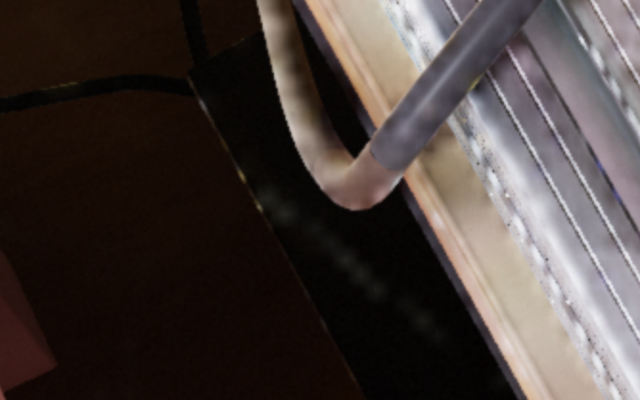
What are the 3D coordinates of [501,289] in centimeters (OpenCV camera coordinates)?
(3.3, 1.7, 54.7)

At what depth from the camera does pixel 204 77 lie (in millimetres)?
1265

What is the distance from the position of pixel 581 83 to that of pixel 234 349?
0.838 metres

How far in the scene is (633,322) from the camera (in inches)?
19.97

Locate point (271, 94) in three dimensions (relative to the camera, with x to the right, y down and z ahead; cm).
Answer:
(-2.1, -4.5, 126.4)

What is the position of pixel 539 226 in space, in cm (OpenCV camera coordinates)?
(3.8, 0.5, 51.1)

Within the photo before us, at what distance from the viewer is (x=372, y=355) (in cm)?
124.5

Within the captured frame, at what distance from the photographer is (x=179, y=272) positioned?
1.361m

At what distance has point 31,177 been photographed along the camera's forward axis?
4.490 ft

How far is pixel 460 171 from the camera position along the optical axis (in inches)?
21.68

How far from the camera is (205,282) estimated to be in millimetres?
1360

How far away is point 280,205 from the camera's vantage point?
4.119ft

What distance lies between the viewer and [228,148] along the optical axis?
1261 millimetres
